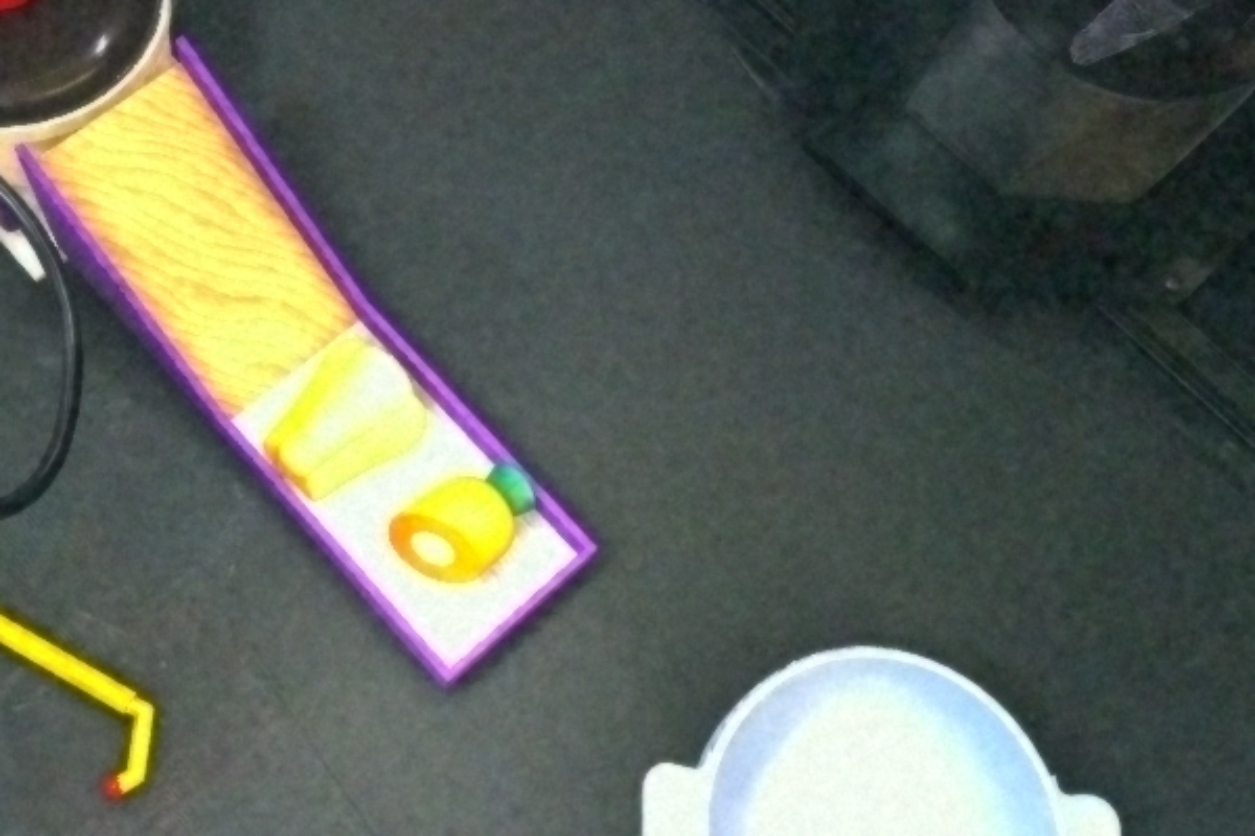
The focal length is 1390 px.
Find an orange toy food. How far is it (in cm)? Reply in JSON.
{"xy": [486, 511], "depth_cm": 48.4}
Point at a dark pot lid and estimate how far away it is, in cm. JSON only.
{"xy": [88, 24], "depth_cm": 50.2}
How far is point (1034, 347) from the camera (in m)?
0.563
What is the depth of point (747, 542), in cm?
52.5
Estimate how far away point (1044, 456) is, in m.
0.546
